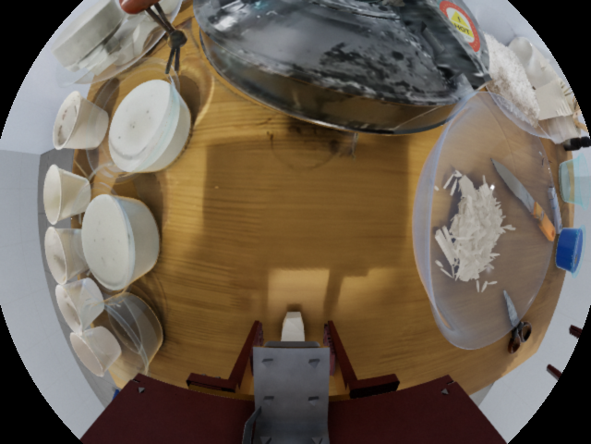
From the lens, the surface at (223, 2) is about 8 centimetres away.
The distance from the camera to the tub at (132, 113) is 13 centimetres.
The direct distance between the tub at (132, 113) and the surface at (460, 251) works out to 32 centimetres.
